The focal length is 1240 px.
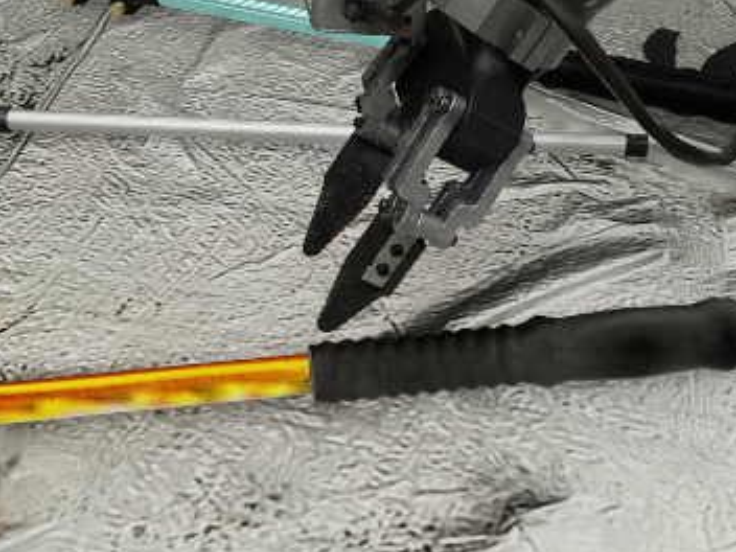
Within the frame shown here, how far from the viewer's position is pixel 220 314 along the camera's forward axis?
0.624m

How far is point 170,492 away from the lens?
522mm

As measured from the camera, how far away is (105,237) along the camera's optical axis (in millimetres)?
680

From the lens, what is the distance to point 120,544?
49.8 centimetres

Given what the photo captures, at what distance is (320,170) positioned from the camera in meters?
0.742

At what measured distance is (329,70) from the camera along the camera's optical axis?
85.3cm

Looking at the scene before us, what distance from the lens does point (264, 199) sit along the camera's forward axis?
71.4 centimetres

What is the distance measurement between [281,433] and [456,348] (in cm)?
8.8

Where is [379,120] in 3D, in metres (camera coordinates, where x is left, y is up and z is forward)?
(-0.005, 0.066, 0.527)

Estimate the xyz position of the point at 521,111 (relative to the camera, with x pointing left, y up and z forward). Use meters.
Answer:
(-0.056, 0.060, 0.457)

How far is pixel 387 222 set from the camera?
1.578ft

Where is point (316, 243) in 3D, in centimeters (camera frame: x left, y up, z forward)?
(2.3, 1.5, 55.6)

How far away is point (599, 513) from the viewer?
51.7 centimetres
